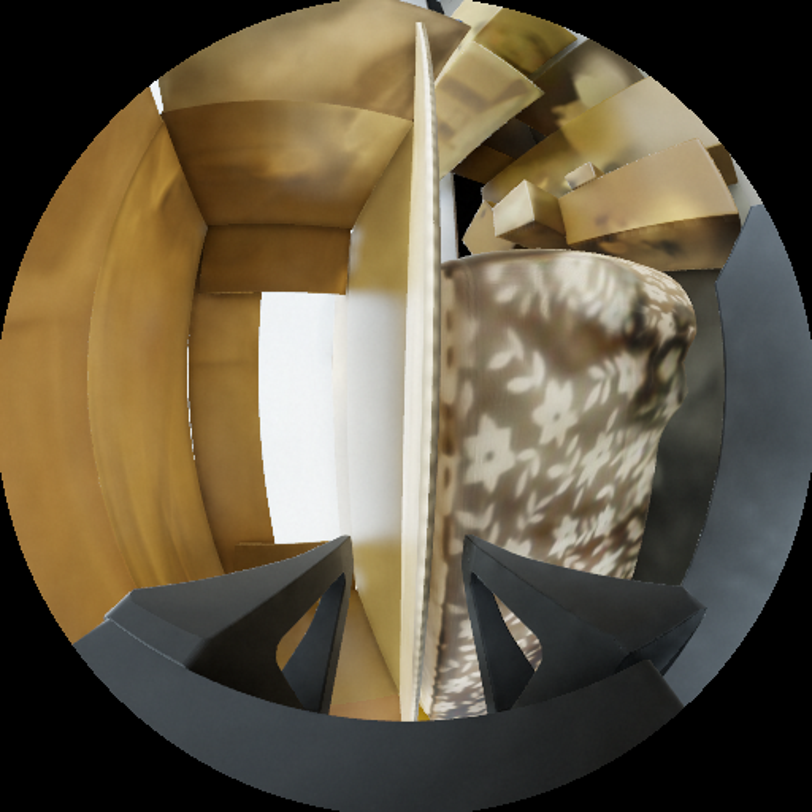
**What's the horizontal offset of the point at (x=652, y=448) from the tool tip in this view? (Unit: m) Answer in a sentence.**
The horizontal offset in the image from the tool tip to the point at (x=652, y=448) is 0.235 m right.

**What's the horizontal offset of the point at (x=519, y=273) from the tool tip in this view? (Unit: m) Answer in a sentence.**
The horizontal offset in the image from the tool tip to the point at (x=519, y=273) is 0.058 m right.

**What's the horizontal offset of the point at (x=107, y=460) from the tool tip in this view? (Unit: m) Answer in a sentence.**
The horizontal offset in the image from the tool tip to the point at (x=107, y=460) is 0.195 m left.

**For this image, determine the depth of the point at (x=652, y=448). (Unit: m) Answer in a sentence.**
As far as I can tell, the point at (x=652, y=448) is 0.196 m from the camera.

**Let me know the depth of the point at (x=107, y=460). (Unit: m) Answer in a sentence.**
The camera is separated from the point at (x=107, y=460) by 0.108 m.

